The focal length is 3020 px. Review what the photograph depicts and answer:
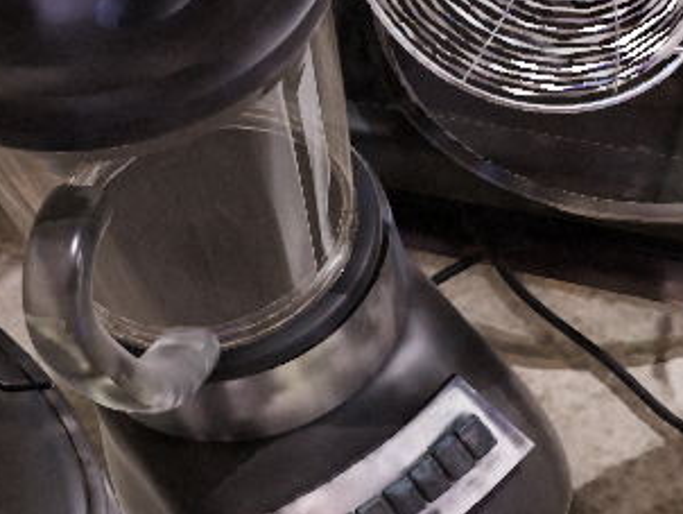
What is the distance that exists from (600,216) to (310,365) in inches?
6.41

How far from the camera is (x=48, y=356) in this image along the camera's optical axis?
1017 mm

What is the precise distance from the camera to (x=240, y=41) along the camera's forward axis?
100.1 centimetres

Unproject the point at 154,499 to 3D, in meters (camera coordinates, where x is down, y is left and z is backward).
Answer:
(0.099, 0.076, -1.234)

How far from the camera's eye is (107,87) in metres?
1.005

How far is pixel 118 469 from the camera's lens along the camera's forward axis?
4.157 ft

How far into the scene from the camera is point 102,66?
3.315ft

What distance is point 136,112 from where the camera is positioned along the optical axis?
3.254ft

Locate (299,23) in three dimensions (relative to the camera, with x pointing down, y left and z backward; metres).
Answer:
(-0.077, 0.014, -1.005)

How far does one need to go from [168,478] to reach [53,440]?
0.803ft

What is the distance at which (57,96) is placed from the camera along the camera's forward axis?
1006 mm

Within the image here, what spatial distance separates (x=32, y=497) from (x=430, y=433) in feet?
0.935

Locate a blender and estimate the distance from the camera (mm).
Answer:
(281,241), 1105 mm

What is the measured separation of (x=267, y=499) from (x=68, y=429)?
0.239 m

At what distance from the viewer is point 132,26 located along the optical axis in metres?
1.018
